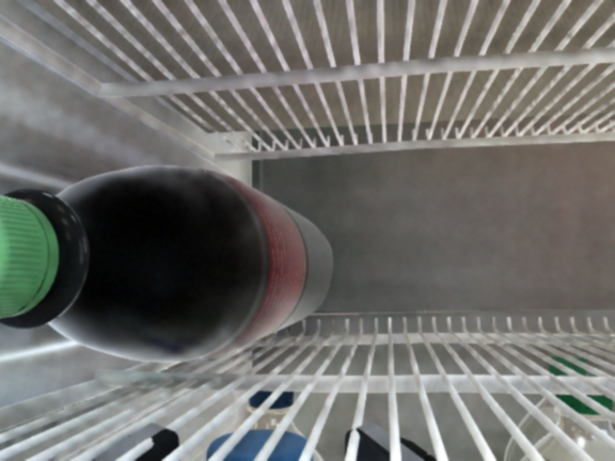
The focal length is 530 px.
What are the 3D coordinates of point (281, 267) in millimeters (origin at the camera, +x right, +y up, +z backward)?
(-11, -16, -228)

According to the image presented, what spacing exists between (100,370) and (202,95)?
153 millimetres

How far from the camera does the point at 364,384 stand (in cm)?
19.9

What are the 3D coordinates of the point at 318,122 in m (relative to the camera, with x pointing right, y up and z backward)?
(0.007, 0.070, -0.348)

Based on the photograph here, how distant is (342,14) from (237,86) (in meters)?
0.057

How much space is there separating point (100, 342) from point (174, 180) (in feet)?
0.192

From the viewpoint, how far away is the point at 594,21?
8.37 inches

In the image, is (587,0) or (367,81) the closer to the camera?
(587,0)

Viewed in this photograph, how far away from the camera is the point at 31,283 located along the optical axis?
0.120 metres

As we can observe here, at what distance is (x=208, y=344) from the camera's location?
0.651ft

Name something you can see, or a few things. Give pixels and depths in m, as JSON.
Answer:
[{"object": "green capped bottle", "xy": [206, 266], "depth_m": 0.175}]

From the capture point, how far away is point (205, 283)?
175mm

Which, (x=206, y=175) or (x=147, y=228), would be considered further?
(x=206, y=175)

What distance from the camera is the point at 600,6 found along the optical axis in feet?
0.659

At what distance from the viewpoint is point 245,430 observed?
0.476 feet

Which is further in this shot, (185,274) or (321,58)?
(321,58)

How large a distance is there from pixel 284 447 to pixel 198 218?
3.03 inches

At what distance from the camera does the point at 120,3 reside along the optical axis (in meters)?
0.193
